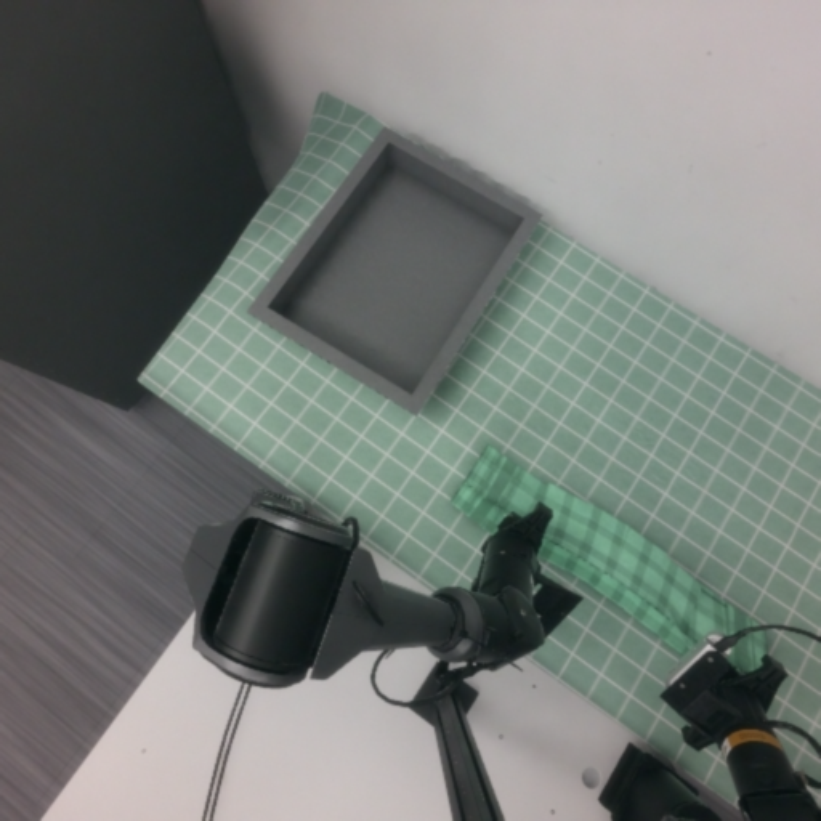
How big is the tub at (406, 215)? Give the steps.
Actual size ~ 29.5 cm
Edge pixels: (317, 215), (479, 317)
Size in pixels = sqrt((479 - 317)**2 + (317 - 215)**2) = 191 px
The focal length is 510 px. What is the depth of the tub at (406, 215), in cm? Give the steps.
Distance = focal length * actual size / size in pixels = 510 * 29.5 / 191 = 78.8 cm
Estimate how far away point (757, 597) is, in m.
0.746
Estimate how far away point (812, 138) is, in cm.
52.6
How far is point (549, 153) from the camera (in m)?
0.745
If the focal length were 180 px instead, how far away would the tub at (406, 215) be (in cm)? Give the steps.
Distance = focal length * actual size / size in pixels = 180 * 29.5 / 191 = 27.8 cm
